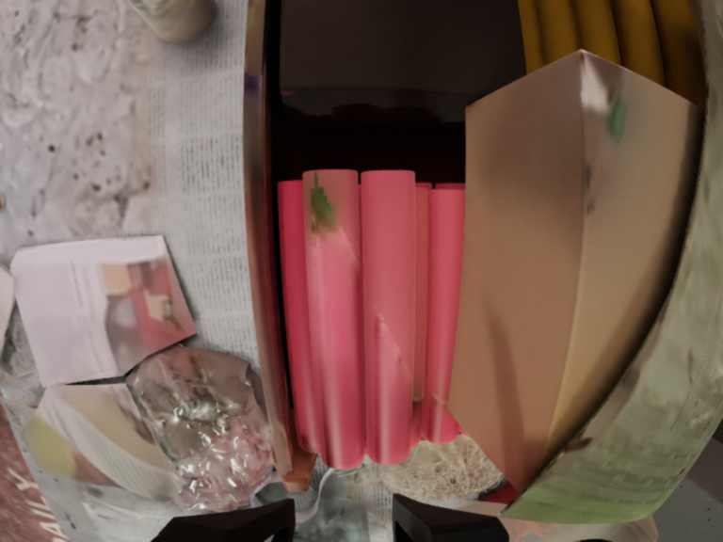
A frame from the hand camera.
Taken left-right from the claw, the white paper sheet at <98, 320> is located 10.4 in left.
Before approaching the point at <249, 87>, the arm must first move 2.4 in left and 8.8 in up.
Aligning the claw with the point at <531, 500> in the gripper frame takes 3.8 in right and 0.5 in down.
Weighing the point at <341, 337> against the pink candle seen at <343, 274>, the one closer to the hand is the point at <341, 337>.
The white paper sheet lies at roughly 12.5 in from the camera.
